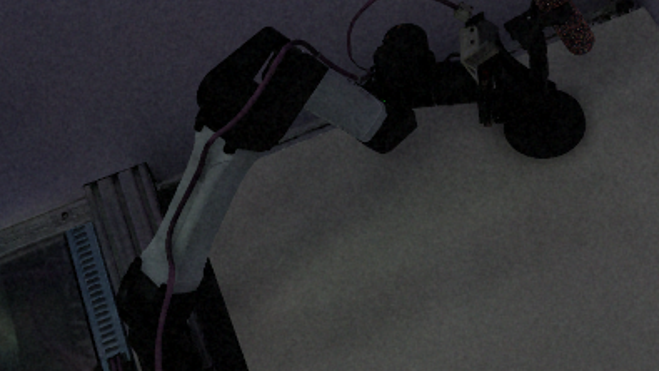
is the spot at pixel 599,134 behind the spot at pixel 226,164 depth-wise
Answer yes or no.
yes
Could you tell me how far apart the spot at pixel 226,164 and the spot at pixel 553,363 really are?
about 46 cm
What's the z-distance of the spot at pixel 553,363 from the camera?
about 153 cm
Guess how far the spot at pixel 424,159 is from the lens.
about 174 cm
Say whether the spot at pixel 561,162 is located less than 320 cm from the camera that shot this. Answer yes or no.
yes
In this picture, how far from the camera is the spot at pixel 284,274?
about 167 cm
